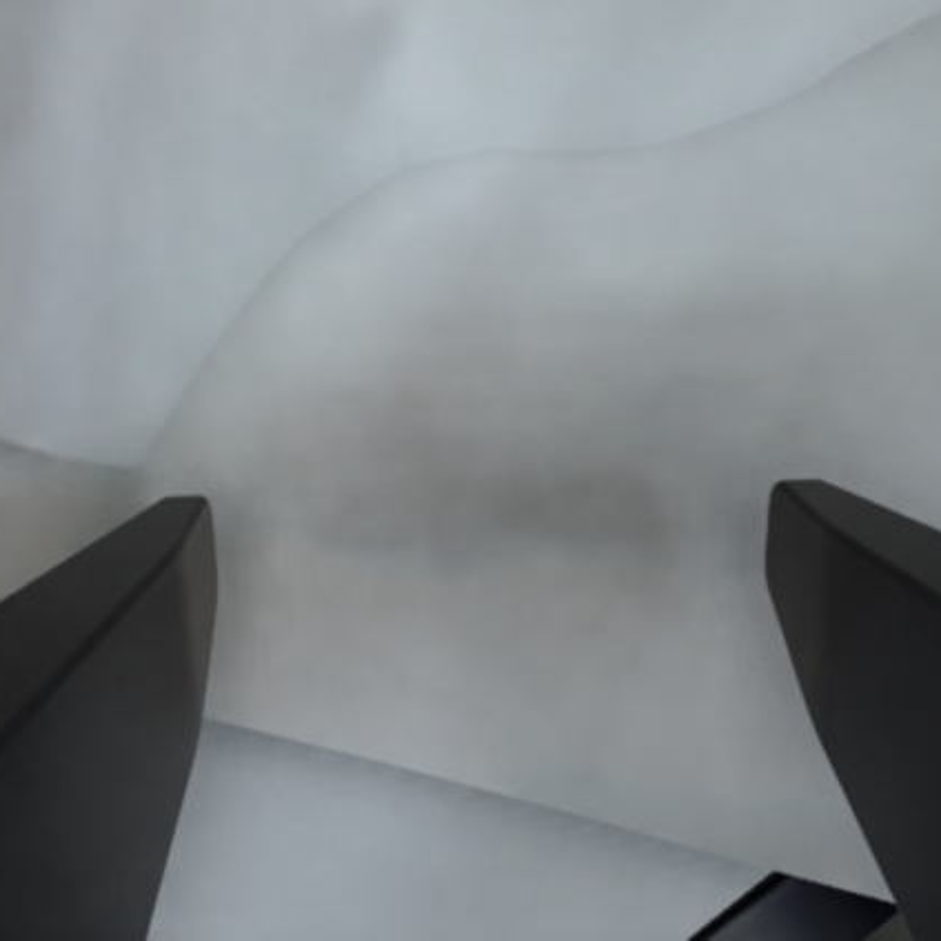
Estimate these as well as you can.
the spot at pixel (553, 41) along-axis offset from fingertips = 0.032 m
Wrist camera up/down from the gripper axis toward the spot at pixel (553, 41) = up
